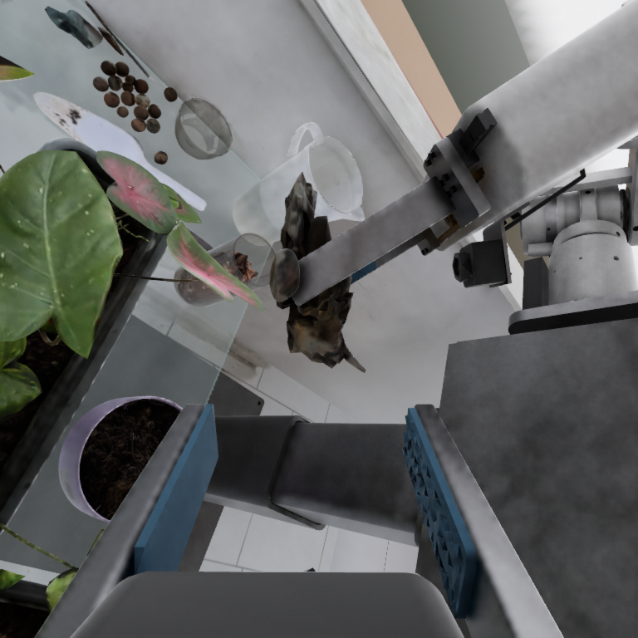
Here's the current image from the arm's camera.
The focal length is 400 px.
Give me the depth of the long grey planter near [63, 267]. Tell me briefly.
27.1 centimeters or so.
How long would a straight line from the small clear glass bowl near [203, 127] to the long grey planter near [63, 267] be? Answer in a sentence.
They're about 58.0 centimeters apart.
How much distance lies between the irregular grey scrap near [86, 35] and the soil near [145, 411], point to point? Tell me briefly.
About 57.6 centimeters.
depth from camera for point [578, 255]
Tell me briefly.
Maybe 49.5 centimeters.
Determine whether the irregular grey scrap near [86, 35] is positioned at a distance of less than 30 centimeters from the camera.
nope
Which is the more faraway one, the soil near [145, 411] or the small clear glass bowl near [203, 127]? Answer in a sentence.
The small clear glass bowl is further away.
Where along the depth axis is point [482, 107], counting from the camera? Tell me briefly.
Roughly 15.9 centimeters.
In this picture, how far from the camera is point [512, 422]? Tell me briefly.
Approximately 39.0 centimeters.
